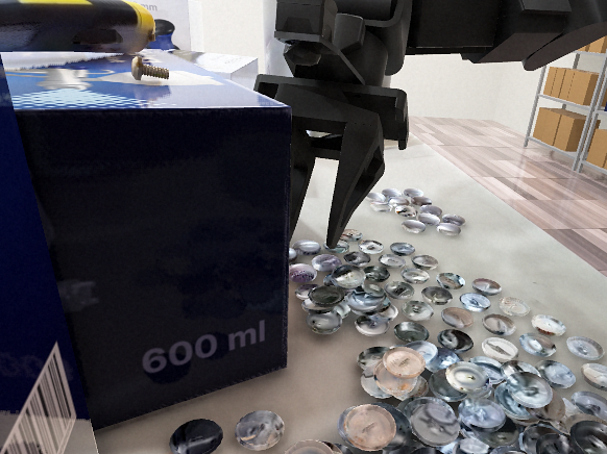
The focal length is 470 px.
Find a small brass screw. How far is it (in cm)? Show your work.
Pixel: (163, 73)
Opposite edges: (131, 68), (165, 68)
Size in pixels = 165 - 131 = 34 px
Real size ~ 1.4 cm
Depth = focal length * real size / size in pixels = 470 * 1.4 / 34 = 19.4 cm
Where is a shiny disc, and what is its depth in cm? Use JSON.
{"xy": [531, 343], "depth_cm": 27.0}
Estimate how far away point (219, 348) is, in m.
0.206
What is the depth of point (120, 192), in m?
0.157
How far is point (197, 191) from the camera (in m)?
0.171
